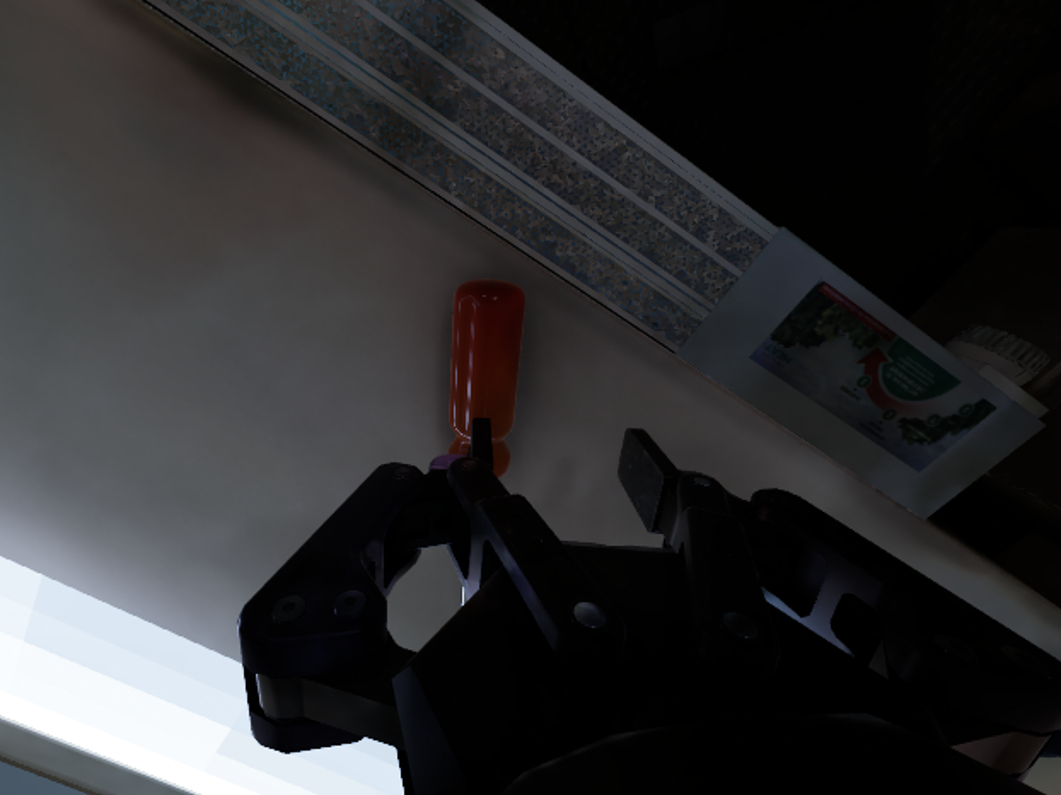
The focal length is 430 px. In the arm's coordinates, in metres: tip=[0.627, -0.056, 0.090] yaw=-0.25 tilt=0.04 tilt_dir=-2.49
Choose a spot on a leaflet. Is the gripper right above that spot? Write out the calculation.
Leaflet: pixel (811, 350)
Where the gripper would land: (544, 405)
Error right in the image ≈ 0.234 m
Error up in the image ≈ 0.001 m
Image right, in the arm's axes = (cos(yaw), sin(yaw)) = (cos(-0.25), sin(-0.25)) = (0.969, -0.247)
Image up, in the arm's axes = (-sin(yaw), cos(yaw)) = (0.247, 0.969)
Move = error right × image right + error up × image up = 0.234 × (0.969, -0.247) + 0.001 × (0.247, 0.969) = (0.227, -0.057) m
Goal = tip + move = (0.627, -0.056) + (0.227, -0.057) = (0.854, -0.113) m
Distance to move = √(0.227² + (-0.057)²) = 0.234 m
Lined up (within 0.02 m)? 0.234 ≥ 0.02, so no
